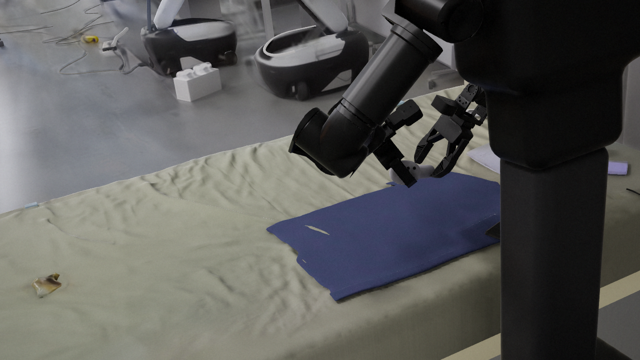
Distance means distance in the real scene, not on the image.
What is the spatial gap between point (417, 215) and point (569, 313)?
0.54 metres

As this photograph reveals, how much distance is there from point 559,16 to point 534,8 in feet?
0.18

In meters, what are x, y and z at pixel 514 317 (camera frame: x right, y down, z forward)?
(0.412, 0.291, 1.458)

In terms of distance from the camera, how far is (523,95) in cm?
119.1

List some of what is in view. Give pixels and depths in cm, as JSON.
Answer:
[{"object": "dark blue cloth", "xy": [364, 252], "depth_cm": 171.7}]

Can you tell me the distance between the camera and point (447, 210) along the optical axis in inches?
73.76

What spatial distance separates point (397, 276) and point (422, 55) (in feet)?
2.09

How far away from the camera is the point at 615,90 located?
4.127 feet

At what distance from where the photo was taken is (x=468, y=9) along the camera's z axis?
1.10 metres

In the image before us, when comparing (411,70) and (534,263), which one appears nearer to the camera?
(411,70)

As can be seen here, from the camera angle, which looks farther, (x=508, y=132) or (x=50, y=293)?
(x=50, y=293)

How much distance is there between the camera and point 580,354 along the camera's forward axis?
1.48 m

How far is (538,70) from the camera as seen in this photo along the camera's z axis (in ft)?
3.72

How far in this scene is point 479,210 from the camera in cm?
185.7

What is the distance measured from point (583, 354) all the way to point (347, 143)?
0.75m

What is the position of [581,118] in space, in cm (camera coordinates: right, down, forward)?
(47.1, -11.0, 123.8)

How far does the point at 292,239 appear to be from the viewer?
71.64 inches

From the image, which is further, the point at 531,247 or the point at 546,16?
the point at 531,247
